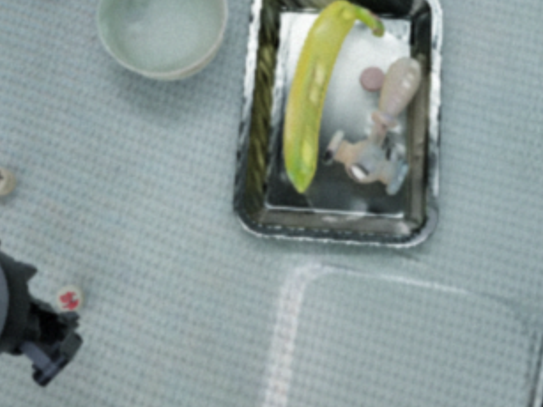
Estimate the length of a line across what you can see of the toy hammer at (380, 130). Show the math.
True size ≈ 12.7 cm
Endpoints: (356, 180), (416, 61)
Apparent size = √((416 - 356)² + (180 - 61)²) = 133 px
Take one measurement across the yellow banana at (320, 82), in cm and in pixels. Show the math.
True size ≈ 16.3 cm
Endpoints: (284, 155), (359, 7)
Apparent size = √((359 - 284)² + (155 - 7)²) = 166 px
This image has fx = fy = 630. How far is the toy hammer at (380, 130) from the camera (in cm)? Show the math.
Distance from the camera = focal length · true size / apparent size = 630 · 12.7 / 133 = 60.2 cm
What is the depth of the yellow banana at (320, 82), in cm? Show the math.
Distance from the camera = focal length · true size / apparent size = 630 · 16.3 / 166 = 61.9 cm
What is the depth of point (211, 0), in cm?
61.5
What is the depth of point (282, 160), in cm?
60.5
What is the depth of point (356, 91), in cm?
61.8
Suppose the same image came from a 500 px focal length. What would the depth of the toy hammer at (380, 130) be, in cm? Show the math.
Distance from the camera = focal length · true size / apparent size = 500 · 12.7 / 133 = 47.7 cm
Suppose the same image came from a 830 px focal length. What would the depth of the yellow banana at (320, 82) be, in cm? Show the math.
Distance from the camera = focal length · true size / apparent size = 830 · 16.3 / 166 = 81.5 cm
